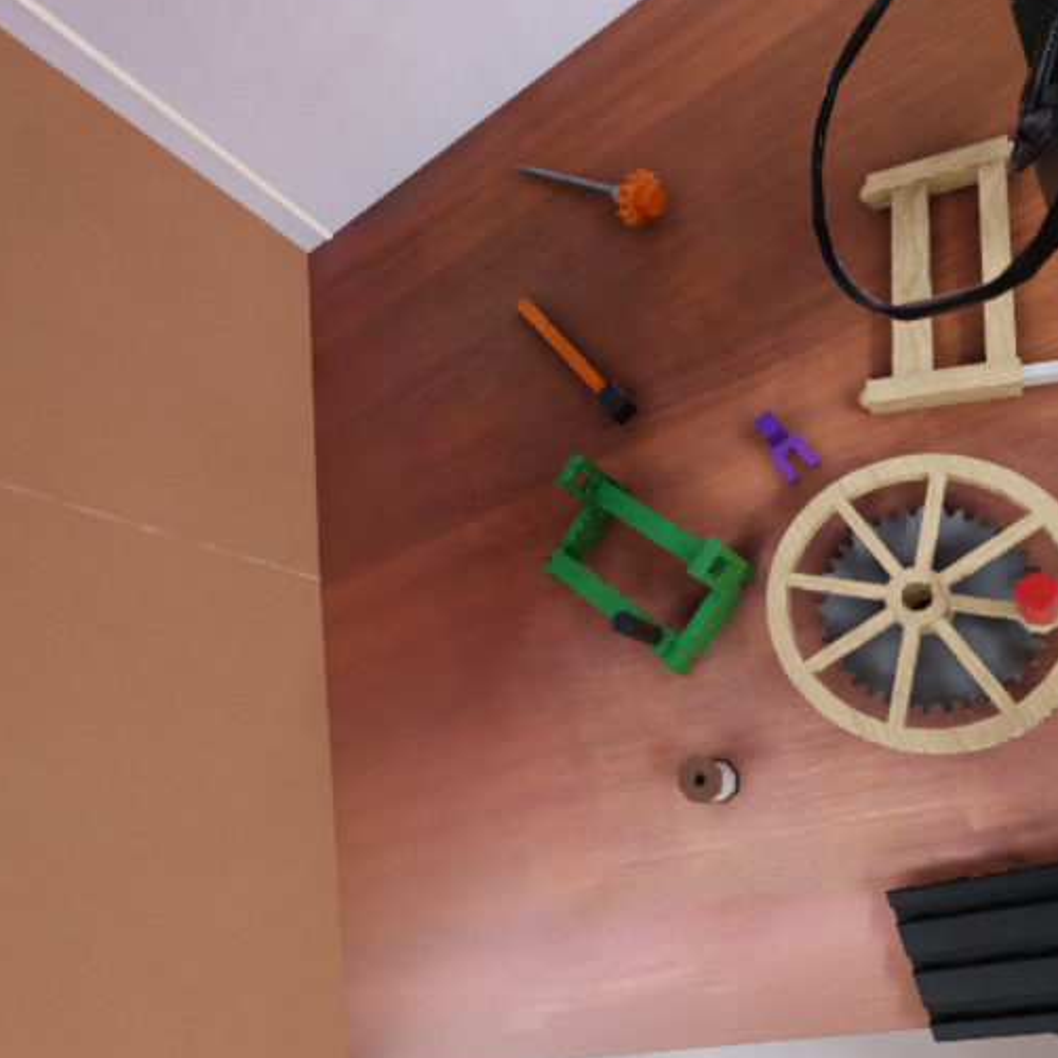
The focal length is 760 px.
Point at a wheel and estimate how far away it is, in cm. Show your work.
Pixel: (955, 557)
Edge pixels: (935, 453), (935, 753)
Apparent size = 753 - 453 = 300 px
True size ≈ 15.1 cm
Distance = focal length * true size / apparent size = 760 * 15.1 / 300 = 38.3 cm
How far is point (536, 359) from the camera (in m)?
0.626
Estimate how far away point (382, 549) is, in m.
0.662
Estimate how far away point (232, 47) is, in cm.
65.3
